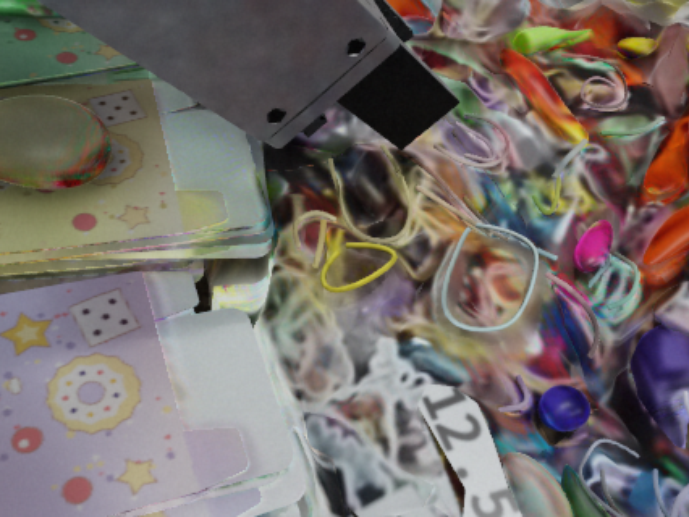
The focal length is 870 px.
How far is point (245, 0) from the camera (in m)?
0.189
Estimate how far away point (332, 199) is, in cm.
35.3
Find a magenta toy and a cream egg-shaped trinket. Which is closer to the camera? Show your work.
Magenta toy: pixel (596, 256), depth ≈ 36.2 cm
Cream egg-shaped trinket: pixel (15, 131), depth ≈ 30.1 cm
Comparison: 30.1 < 36.2
Closer to the camera: cream egg-shaped trinket
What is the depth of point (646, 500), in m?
0.324
